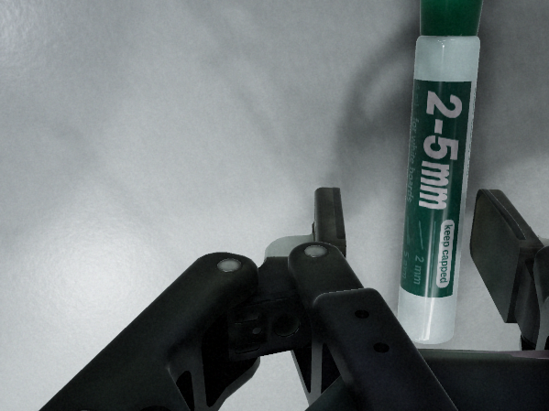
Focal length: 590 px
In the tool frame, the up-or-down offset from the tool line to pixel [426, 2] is 0.060 meters up.
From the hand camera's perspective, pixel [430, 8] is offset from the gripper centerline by 0.058 meters up.
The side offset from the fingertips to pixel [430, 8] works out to 0.003 meters to the right.
